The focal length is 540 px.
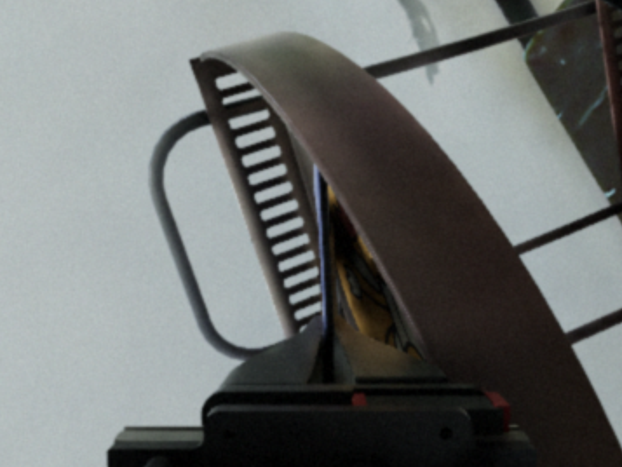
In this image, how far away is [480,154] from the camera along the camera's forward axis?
125.5cm

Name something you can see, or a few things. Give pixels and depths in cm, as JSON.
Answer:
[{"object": "dark brown rack", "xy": [453, 269], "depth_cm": 15.6}, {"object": "blue round mat", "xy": [321, 187], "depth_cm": 18.2}]

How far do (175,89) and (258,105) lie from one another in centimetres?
91.4

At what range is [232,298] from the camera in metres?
1.061

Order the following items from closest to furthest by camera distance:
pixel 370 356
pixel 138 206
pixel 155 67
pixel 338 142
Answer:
pixel 370 356, pixel 338 142, pixel 138 206, pixel 155 67

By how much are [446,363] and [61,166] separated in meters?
1.086

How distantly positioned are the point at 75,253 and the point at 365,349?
3.299 feet

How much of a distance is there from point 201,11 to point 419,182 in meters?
1.205

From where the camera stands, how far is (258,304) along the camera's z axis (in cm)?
106.7

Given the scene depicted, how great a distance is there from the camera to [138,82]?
1.156m

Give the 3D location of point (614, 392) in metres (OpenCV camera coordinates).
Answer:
(0.656, 0.345, 1.145)

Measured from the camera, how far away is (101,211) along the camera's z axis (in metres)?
1.065

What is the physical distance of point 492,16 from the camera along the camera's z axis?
1380 mm

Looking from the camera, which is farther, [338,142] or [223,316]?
[223,316]

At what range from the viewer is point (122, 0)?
3.953 feet

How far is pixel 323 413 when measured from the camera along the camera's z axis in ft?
0.324

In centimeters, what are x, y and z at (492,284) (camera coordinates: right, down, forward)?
(5.3, 1.5, 15.5)

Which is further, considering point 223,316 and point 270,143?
point 223,316
